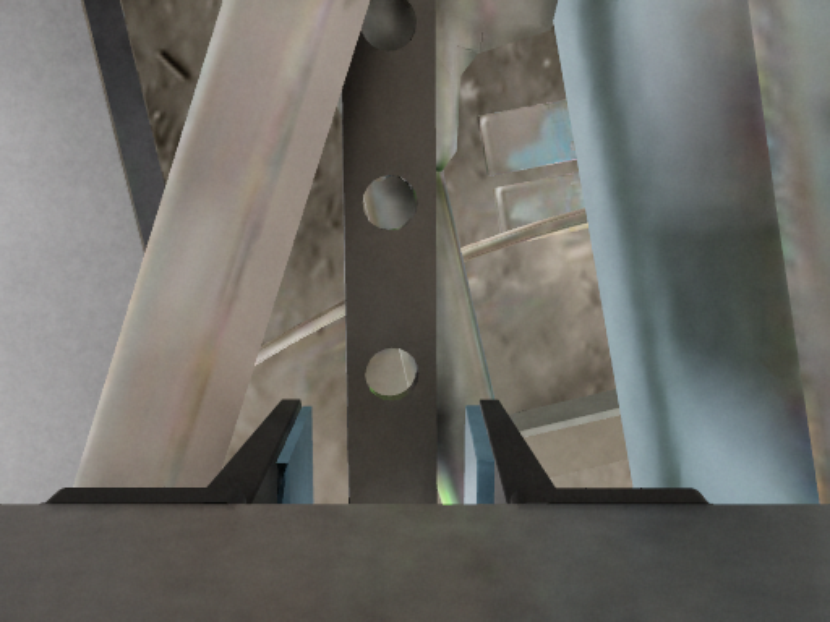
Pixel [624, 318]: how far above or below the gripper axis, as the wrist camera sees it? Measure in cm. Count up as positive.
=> +2.4
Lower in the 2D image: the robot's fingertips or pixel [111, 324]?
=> the robot's fingertips
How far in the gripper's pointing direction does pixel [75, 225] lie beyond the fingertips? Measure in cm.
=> 34.0
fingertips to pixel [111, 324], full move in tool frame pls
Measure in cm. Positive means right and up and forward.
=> [-16.8, -2.7, +34.1]
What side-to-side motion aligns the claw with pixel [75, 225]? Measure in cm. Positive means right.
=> -18.5
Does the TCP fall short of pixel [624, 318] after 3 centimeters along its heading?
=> yes
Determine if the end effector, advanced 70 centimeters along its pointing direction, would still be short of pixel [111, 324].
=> no
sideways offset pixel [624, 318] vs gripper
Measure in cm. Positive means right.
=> +6.0
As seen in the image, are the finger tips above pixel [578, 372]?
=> no
